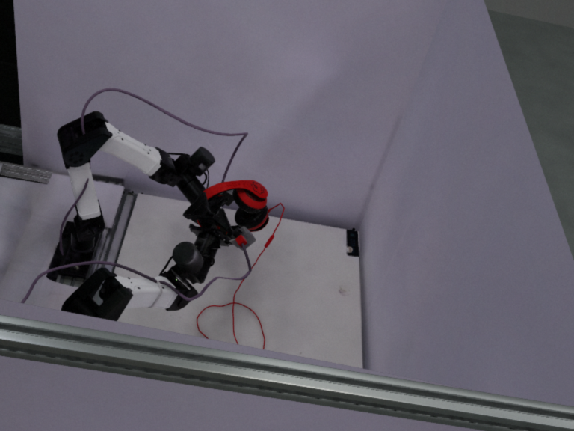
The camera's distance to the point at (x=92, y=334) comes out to 73 centimetres.
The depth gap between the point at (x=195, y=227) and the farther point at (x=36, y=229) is 34 centimetres.
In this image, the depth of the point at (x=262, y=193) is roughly 182 centimetres.
